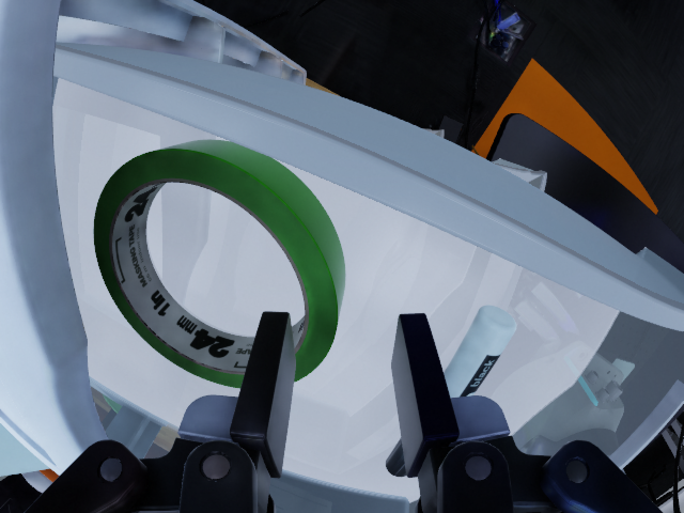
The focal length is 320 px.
hand-cam up/down offset from the tool axis to the green tape roll at pixel (213, 363)	down by 0.036 m
required fingertip move to reach the point at (122, 30)	left by 0.093 m; up by 0.103 m; forward by 0.059 m
forward end effector travel left to the green tape roll at pixel (213, 363)	0.020 m
hand lateral shift for the green tape roll at pixel (213, 363)	left by 0.055 m
